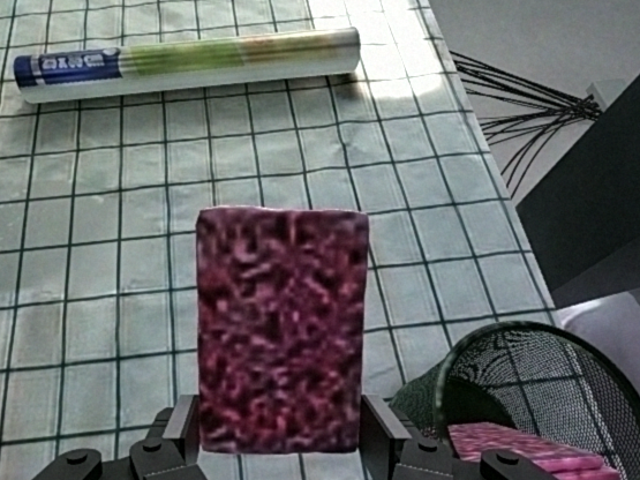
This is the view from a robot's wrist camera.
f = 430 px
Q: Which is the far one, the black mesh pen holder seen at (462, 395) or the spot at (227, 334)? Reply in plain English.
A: It would be the black mesh pen holder seen at (462, 395).
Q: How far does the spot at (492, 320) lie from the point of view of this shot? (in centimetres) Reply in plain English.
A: 32.5 cm, roughly.
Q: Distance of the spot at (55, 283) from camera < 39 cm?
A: Yes.
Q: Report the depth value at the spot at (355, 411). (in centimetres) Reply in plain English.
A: About 15.6 cm.
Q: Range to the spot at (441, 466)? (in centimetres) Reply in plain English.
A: About 10.8 cm from the camera.
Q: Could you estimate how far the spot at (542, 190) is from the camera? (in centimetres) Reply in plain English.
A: The depth is 64.0 cm.
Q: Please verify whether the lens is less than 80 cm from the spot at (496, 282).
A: Yes.
